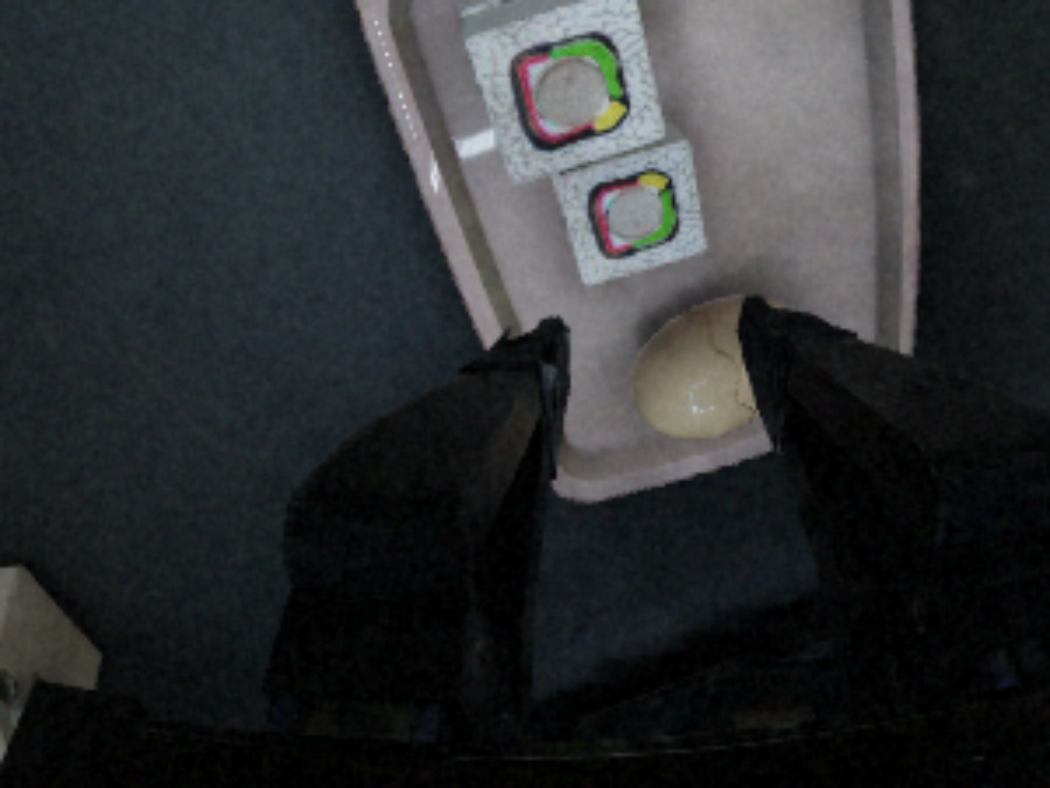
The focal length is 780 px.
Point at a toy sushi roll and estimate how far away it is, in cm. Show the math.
Location: (575, 92)
Opposite edges: (487, 101), (647, 50)
Size in pixels = √((647 − 487)² + (101 − 50)²) = 168 px
True size ≈ 3.7 cm
Distance = focal length × true size ÷ size in pixels = 780 × 3.7 ÷ 168 = 17.2 cm
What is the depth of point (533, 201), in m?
0.226
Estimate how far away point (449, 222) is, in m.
0.213
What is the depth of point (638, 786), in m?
0.057
